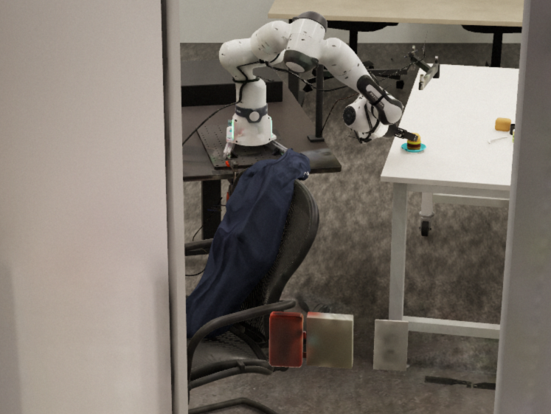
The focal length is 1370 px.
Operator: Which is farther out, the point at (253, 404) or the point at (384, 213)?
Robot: In terms of distance to the camera, between the point at (253, 404) and the point at (384, 213) the larger belongs to the point at (384, 213).
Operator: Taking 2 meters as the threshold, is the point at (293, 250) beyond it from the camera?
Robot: Yep.
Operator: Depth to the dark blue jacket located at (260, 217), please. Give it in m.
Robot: The dark blue jacket located at (260, 217) lies at roughly 4.41 meters from the camera.
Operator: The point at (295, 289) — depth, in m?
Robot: From the lens, the point at (295, 289) is about 5.90 meters away.
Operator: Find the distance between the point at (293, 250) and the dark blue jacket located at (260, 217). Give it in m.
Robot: The distance of the point at (293, 250) from the dark blue jacket located at (260, 217) is about 0.19 meters.
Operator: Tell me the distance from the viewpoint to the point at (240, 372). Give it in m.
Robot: The camera sees the point at (240, 372) at a depth of 4.24 meters.
